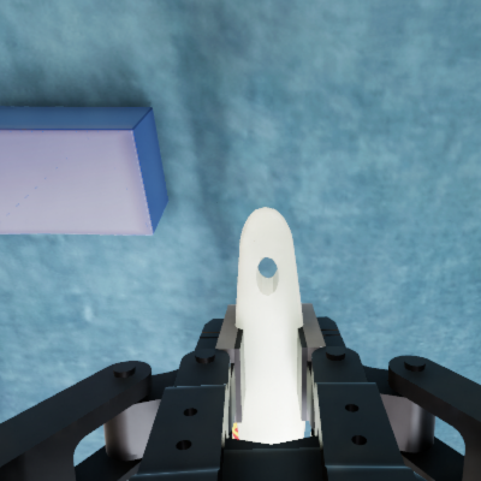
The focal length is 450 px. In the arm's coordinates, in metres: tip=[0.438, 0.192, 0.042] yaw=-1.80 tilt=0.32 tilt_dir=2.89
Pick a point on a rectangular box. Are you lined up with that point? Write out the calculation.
Rectangular box: pixel (4, 150)
Spot straight below the gripper: (269, 187)
Gap right in the image: about -0.120 m
Gap up in the image: about 0.037 m
Image right, in the arm's axes = (cos(yaw), sin(yaw)) = (cos(-1.80), sin(-1.80)) = (-0.227, -0.974)
Image up, in the arm's axes = (-sin(yaw), cos(yaw)) = (0.974, -0.227)
Move = gap right * image right + gap up * image up = -0.120 * (-0.227, -0.974) + 0.037 * (0.974, -0.227) = (0.063, 0.108) m
Target = tip + move = (0.438, 0.192) + (0.063, 0.108) = (0.501, 0.300) m
Distance to move = sqrt(0.063^2 + 0.108^2) = 0.125 m
Lined up (within 0.02 m)? 0.125 >= 0.02, so no
